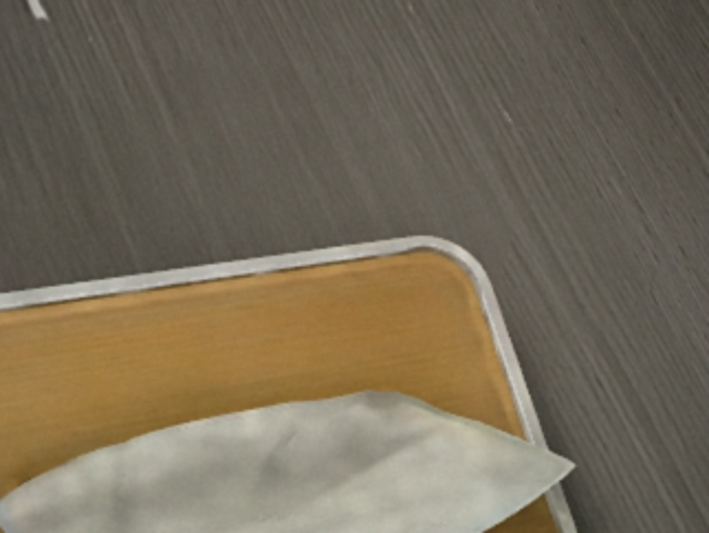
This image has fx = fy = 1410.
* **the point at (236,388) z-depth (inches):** 15.1
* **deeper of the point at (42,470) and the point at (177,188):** point at (177,188)
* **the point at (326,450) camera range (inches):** 14.5
